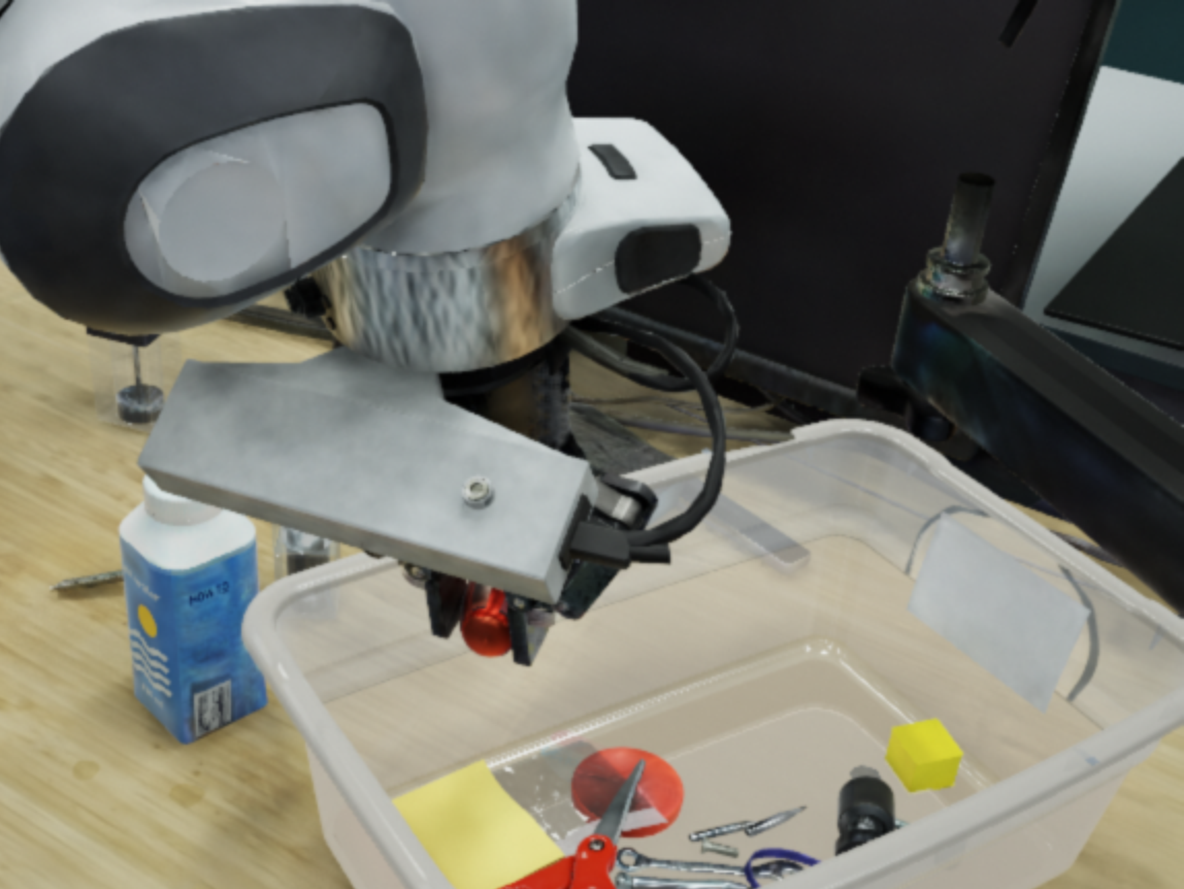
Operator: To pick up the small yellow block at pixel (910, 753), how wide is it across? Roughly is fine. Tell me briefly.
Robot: Just about 4 centimetres.
